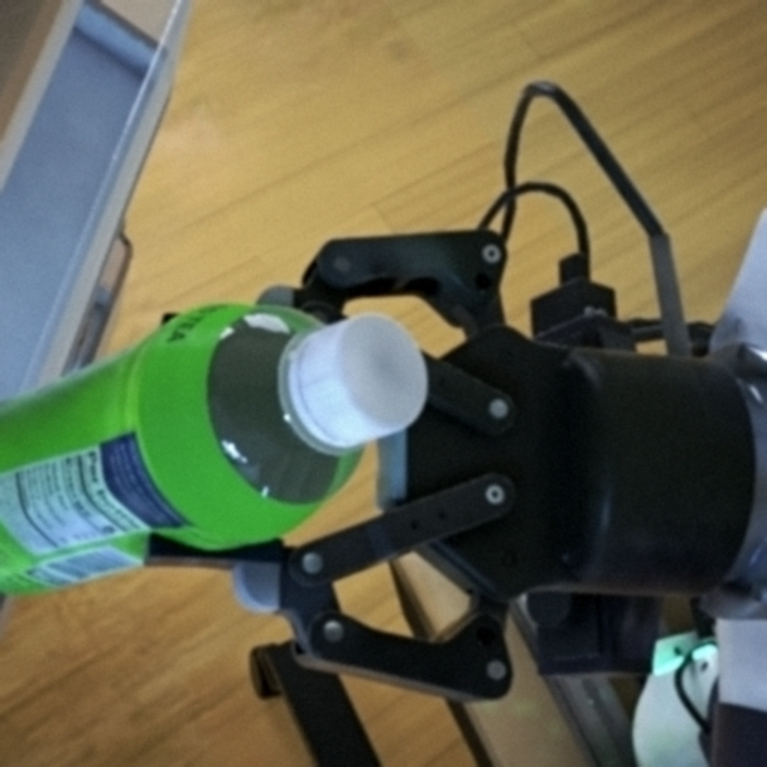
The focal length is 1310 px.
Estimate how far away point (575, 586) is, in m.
0.39
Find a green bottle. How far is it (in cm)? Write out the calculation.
Position in the image: (93, 441)
Opposite edges: (144, 338), (191, 545)
Span in pixels = √((191 − 144)² + (545 − 338)²) = 212 px
Physical span ≈ 5.6 cm
Distance from the camera = focal length × physical span ÷ span in pixels = 1310 × 5.6 ÷ 212 = 34.6 cm
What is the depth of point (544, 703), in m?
1.12
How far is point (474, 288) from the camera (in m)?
0.40
